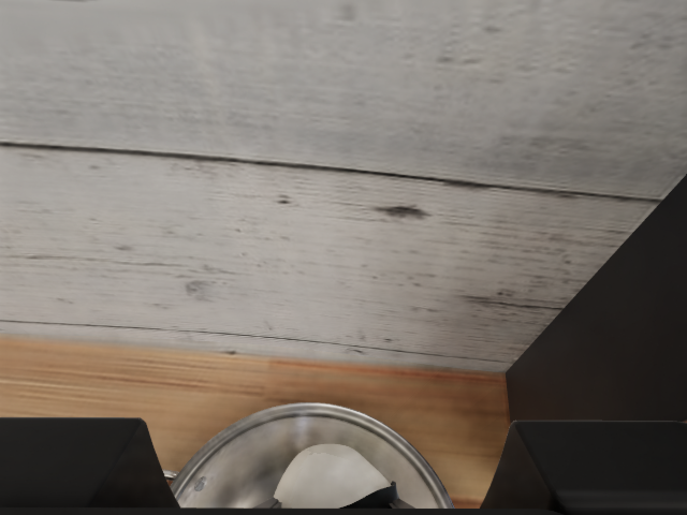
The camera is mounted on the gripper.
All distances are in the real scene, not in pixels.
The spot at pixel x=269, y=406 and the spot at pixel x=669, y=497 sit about 17.4 cm from each other.
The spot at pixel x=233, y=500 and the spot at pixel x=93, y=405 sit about 7.1 cm from each other.
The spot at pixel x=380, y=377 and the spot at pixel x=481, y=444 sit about 4.7 cm from each other.
